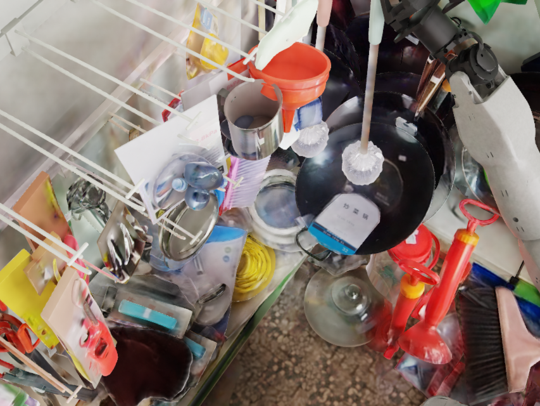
[request] distance between the pink broom near (x=501, y=359) and the pale green sheet near (x=277, y=42)?
[reply] 1.12 meters
[request] If I drew a straight line from pixel (x=377, y=342) to the steel mug near (x=256, y=146), how long would it be?
[reply] roughly 0.98 meters
[request] Find the distance between the steel mug near (x=256, y=146) and the camera.
[reply] Looks like 0.90 meters.
[request] Camera-to-red pump plunger near (x=432, y=306) range?
[reply] Somewhere near 1.63 meters.
[request] How far from the green handled brush near (x=366, y=163) is the red pump plunger near (x=432, y=306)?
[reply] It comes to 0.46 meters.
[request] Less than 1 meter from the camera: is that where the pink broom near (x=501, y=359) is?
[reply] nope
[request] Which is farther from the spot the photo was taken from, pixel (x=476, y=358) or the green handled brush near (x=366, y=163)?
[reply] Pixel (x=476, y=358) is the more distant one.
